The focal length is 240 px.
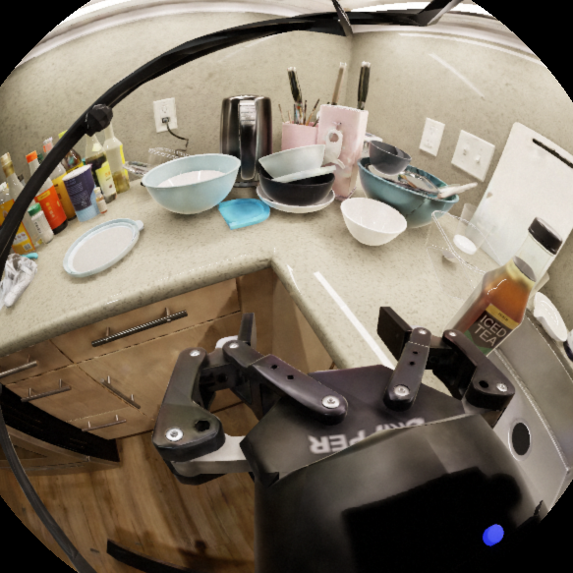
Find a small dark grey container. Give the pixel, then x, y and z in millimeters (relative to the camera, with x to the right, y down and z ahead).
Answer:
(389, 154), at (224, -286, 433)

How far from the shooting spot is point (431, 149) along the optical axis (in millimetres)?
576

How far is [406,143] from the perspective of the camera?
654mm

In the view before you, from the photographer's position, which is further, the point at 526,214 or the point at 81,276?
the point at 526,214

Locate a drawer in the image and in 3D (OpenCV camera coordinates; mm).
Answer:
(68, 402), at (-632, 334, 428)

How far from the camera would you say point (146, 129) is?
1.870 feet

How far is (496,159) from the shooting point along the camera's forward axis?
403 mm

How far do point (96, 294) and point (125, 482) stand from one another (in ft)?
3.317

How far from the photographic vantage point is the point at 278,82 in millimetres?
648

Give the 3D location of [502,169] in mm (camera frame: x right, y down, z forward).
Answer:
(549, -298, 379)

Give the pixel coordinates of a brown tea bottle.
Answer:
(510,294)

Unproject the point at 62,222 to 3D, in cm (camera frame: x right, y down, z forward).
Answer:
(-61.9, -18.2, 44.0)

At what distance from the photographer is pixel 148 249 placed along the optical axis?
39.5 centimetres

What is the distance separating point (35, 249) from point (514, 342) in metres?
1.292

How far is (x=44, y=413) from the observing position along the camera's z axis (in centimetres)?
39.8

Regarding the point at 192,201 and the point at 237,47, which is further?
the point at 237,47

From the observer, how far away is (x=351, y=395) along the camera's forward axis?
0.079 meters

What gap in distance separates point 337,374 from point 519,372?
0.680 meters

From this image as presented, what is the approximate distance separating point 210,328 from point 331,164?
481mm

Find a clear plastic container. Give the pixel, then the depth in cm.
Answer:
(456, 273), 31.5 cm
